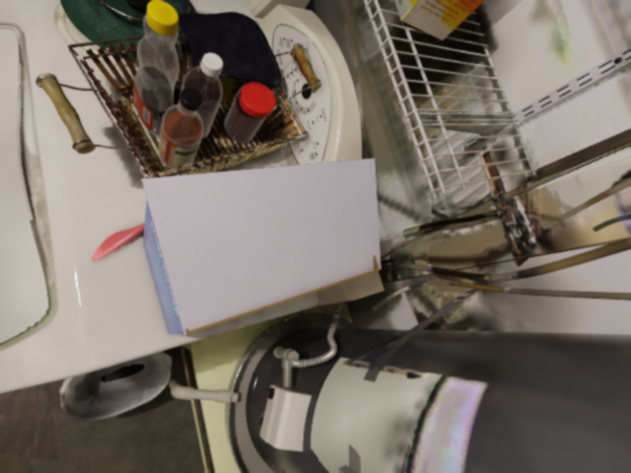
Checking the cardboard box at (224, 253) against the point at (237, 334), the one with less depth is the cardboard box at (224, 253).
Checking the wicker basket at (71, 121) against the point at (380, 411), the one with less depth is the wicker basket at (71, 121).
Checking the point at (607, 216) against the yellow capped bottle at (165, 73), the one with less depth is the yellow capped bottle at (165, 73).
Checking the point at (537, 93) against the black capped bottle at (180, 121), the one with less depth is the black capped bottle at (180, 121).
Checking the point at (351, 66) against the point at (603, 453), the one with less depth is the point at (603, 453).
